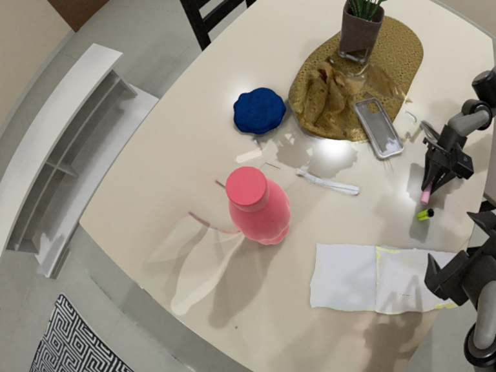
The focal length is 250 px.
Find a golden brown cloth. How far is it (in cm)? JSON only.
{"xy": [318, 89], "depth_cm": 53.4}
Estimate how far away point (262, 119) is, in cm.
53.0
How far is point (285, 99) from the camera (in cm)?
56.4
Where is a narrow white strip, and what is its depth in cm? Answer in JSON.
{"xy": [351, 188], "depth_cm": 48.2}
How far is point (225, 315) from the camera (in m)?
0.454
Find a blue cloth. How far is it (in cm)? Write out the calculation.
Position in the image: (255, 118)
Endpoints: (233, 119), (284, 103)
Size in the image = √((284 - 233)² + (119 - 103)²) = 53 px
True size ≈ 12.2 cm
Depth = focal length × true size / size in the image = 250 × 12.2 / 53 = 57.5 cm
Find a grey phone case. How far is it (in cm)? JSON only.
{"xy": [372, 128], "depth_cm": 50.8}
